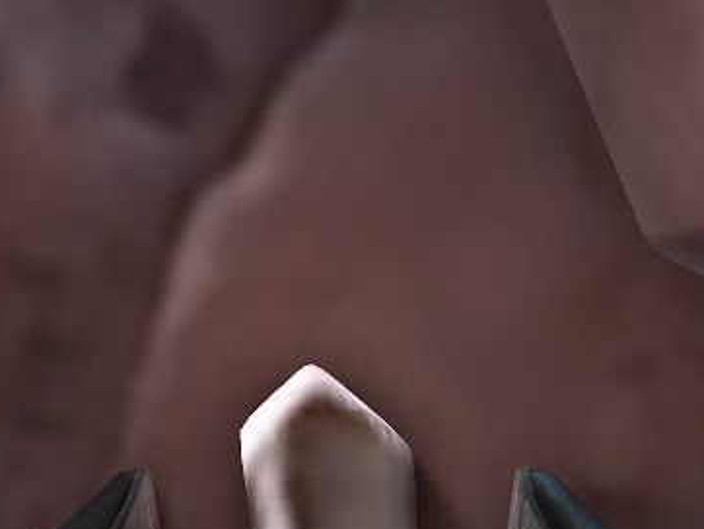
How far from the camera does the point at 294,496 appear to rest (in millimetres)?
102

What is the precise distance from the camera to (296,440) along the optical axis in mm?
101

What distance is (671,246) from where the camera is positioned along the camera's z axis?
0.044 metres

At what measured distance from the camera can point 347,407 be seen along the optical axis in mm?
103

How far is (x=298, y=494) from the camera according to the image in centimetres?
10.2

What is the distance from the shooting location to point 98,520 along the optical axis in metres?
0.084

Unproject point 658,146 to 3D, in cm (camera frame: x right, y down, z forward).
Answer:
(1.4, -0.5, 4.0)

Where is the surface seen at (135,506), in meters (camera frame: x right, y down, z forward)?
(-0.023, 0.026, 0.088)

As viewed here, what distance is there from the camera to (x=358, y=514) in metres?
0.103

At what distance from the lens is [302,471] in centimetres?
10.2

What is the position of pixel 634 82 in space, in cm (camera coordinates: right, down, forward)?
(1.3, -0.8, 4.0)

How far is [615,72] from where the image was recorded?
0.042m
